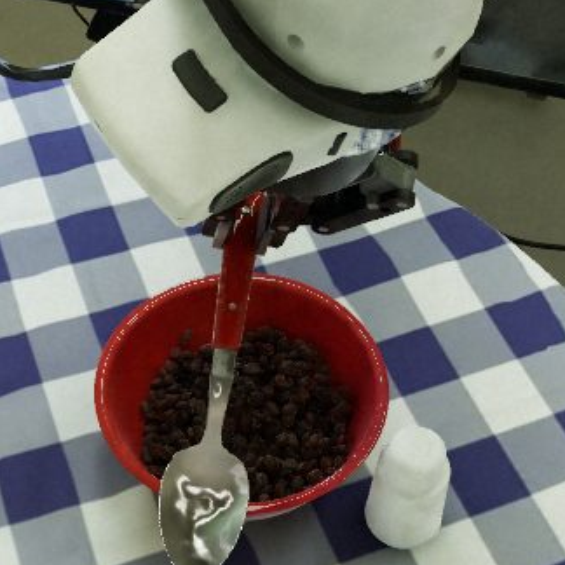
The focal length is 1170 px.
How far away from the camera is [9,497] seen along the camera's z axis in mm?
663

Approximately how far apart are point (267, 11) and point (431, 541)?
392 mm

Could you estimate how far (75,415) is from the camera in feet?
2.30

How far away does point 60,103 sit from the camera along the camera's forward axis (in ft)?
2.88

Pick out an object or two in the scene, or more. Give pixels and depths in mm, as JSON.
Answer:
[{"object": "red bowl", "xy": [281, 297], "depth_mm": 703}, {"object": "white container", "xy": [421, 485], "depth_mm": 609}, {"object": "red handled spoon", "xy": [210, 478], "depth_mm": 543}]

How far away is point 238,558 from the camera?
2.112 ft

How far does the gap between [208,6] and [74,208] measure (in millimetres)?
466

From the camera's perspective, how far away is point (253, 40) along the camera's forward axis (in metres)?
0.35

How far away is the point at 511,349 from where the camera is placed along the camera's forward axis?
743 mm

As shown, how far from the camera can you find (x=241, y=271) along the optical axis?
0.56 m

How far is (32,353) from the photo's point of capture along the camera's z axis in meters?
0.73

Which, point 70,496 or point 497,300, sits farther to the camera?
point 497,300

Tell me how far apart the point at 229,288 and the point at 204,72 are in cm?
20.5

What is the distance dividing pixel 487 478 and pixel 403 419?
6.1cm

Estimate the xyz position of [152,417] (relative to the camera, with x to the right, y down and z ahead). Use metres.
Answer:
(-0.075, 0.078, 0.681)

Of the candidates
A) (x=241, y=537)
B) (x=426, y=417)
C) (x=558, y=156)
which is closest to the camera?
(x=241, y=537)

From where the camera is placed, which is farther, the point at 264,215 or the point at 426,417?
the point at 426,417

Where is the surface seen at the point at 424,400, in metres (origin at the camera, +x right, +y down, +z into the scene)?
(0.087, 0.072, 0.716)
